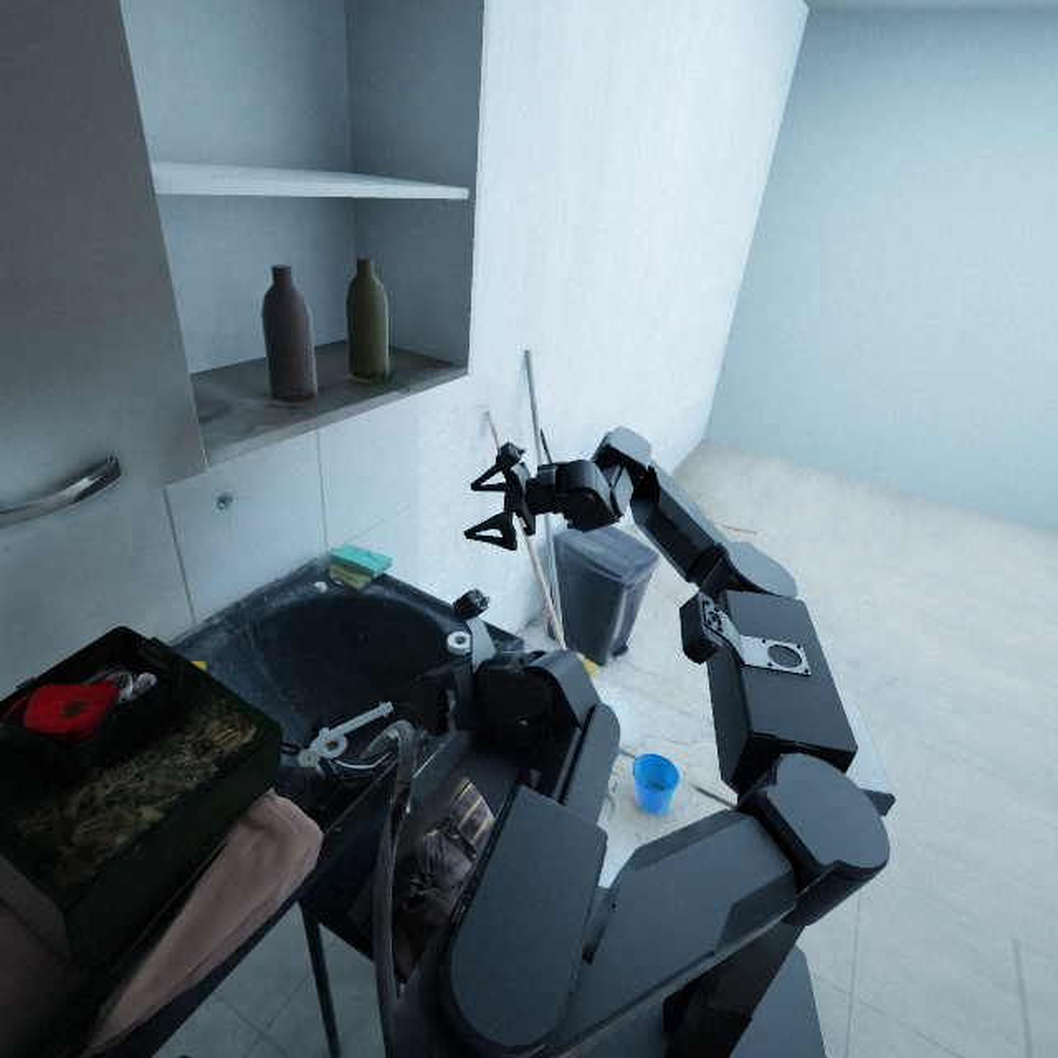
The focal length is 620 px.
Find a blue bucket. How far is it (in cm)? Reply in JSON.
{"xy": [662, 786], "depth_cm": 210.4}
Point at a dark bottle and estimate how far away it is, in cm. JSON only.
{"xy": [296, 331], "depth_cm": 85.5}
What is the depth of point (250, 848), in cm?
74.3
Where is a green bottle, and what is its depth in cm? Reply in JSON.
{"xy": [374, 323], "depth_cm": 98.0}
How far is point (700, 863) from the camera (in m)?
0.507
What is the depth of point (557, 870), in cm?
44.0
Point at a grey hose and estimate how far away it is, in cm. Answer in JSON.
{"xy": [386, 860], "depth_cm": 92.4}
